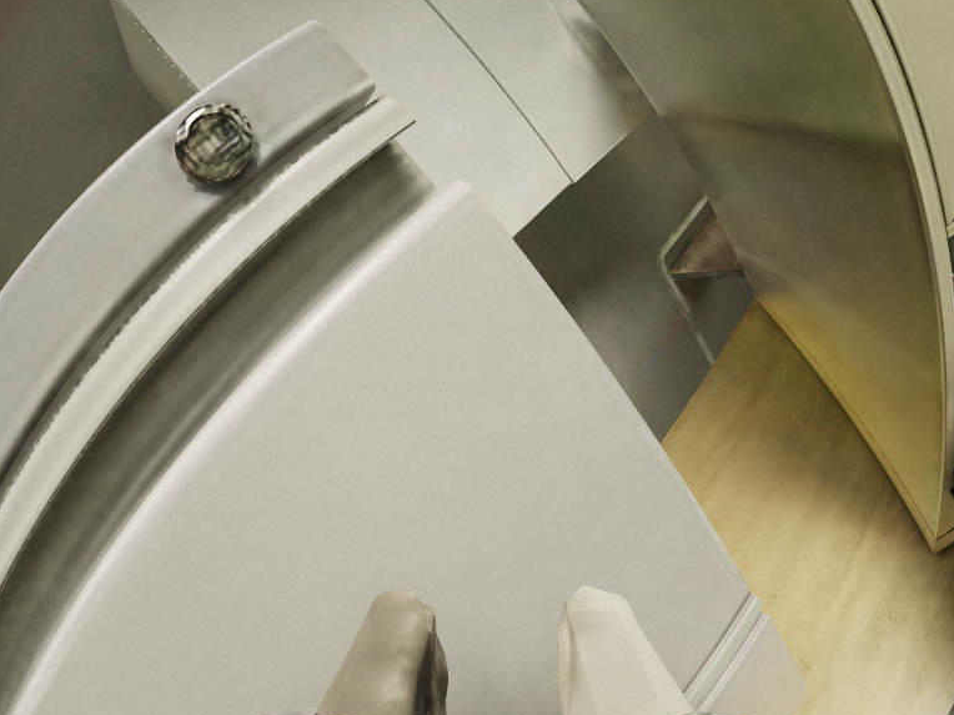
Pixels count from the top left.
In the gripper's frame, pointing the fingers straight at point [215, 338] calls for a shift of 7.7 cm left and 6.0 cm up.
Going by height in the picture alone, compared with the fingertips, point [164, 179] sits higher.
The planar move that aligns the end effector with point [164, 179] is 8.1 cm left and 9.7 cm up.
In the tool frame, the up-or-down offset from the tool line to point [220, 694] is 4.3 cm down.
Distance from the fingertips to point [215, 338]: 10.5 cm.
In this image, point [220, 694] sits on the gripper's left.
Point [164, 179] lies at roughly 8.7 cm from the camera.
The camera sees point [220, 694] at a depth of 10.1 cm.
